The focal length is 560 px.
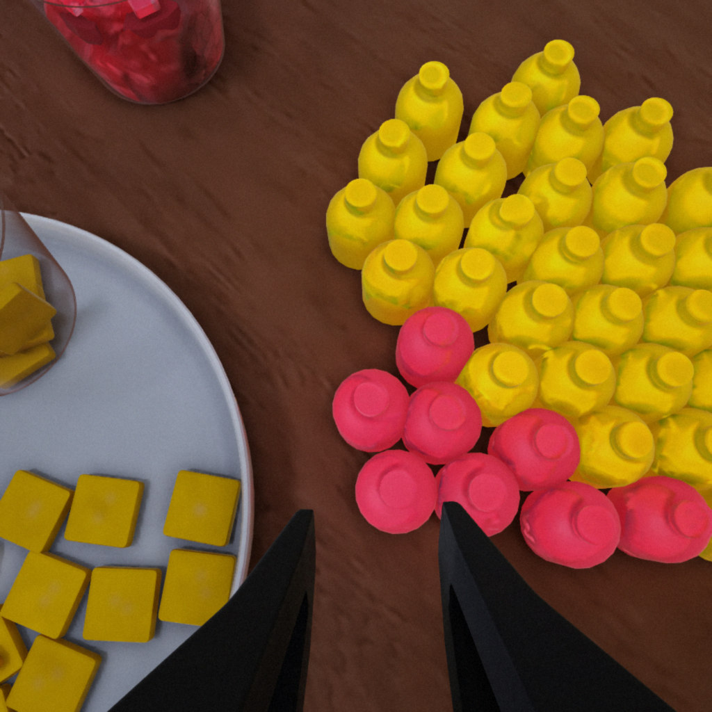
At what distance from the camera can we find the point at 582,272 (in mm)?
200

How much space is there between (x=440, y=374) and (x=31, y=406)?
153mm

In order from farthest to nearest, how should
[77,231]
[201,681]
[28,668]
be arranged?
[77,231] > [28,668] > [201,681]

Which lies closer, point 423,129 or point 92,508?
point 92,508

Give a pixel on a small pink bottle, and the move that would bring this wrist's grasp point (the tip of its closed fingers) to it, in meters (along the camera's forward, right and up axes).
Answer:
(384,405), offset (0.069, 0.005, 0.019)

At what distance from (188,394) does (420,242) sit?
104mm

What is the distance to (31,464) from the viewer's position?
20.6 centimetres

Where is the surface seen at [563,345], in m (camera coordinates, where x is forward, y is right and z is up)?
(0.198, 0.073, 0.004)

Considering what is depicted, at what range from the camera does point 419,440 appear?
19.0 cm

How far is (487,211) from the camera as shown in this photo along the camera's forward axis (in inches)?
8.25

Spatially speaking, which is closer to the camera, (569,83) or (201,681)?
(201,681)

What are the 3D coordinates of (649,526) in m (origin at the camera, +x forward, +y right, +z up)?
(0.178, 0.093, -0.054)

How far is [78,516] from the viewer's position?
0.641 feet

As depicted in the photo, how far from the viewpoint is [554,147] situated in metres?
0.22

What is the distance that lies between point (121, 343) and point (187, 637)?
109 mm

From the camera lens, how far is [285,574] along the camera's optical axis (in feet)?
0.27

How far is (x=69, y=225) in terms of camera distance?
0.701ft

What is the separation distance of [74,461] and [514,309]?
0.553ft
